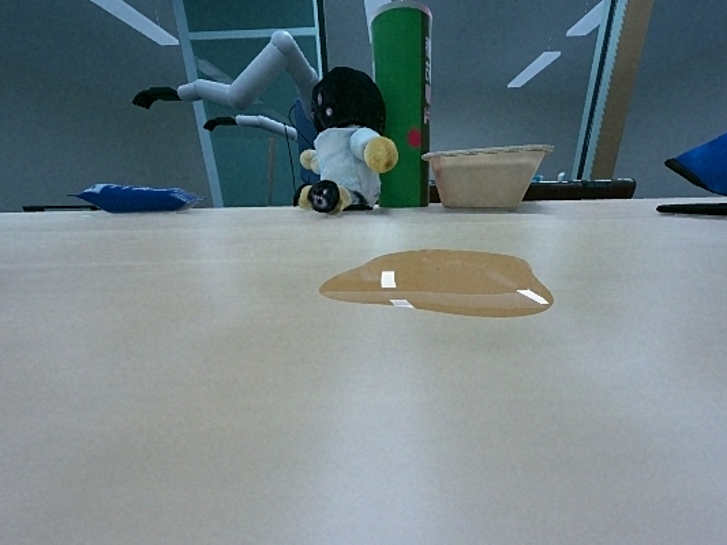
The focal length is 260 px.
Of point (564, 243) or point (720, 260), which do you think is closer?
point (720, 260)

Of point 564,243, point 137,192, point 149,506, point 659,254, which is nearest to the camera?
point 149,506

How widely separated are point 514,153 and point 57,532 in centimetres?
28.7

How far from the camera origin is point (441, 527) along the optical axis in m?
0.017

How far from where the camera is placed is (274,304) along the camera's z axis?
0.055m

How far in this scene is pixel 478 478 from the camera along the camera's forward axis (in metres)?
0.020

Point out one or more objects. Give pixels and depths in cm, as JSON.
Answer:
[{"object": "plush toy", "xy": [363, 146], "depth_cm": 23.4}, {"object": "blue snack packet", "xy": [123, 196], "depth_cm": 33.2}, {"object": "beige lidded food box", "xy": [461, 177], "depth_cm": 25.3}]

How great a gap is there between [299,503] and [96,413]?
2.6 centimetres

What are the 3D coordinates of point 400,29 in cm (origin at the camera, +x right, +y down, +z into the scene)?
(4.1, -24.9, 26.3)

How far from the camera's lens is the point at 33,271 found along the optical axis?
0.090 m

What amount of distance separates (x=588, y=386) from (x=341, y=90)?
28.5 cm

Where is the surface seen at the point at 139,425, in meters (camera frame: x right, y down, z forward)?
(-0.022, 0.015, 0.028)

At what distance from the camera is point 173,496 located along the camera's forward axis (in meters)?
0.021

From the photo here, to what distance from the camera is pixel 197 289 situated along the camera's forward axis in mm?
66

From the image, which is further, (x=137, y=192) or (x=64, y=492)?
(x=137, y=192)

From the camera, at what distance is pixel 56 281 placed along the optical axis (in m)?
0.078

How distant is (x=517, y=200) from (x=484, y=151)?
0.062m

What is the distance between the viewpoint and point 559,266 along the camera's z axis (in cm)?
7.0
